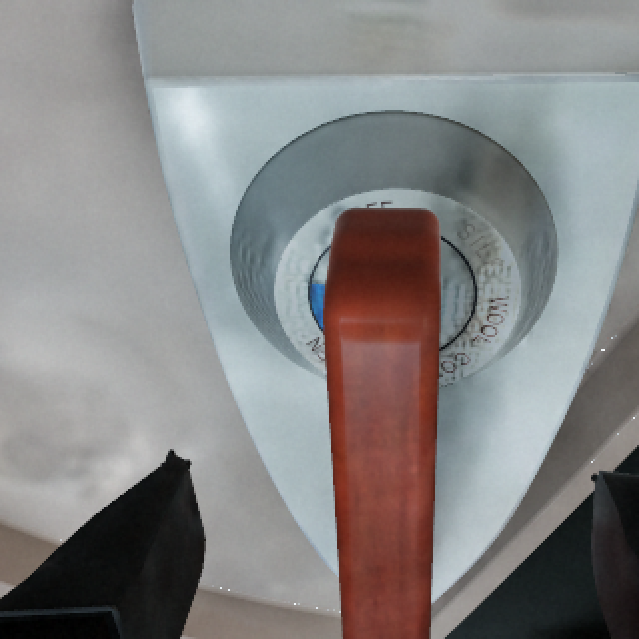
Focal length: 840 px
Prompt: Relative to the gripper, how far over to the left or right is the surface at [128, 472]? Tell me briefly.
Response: 59 mm to the left or so.

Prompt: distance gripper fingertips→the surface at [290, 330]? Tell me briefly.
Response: Something like 28 mm.

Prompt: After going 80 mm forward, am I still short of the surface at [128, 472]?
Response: no

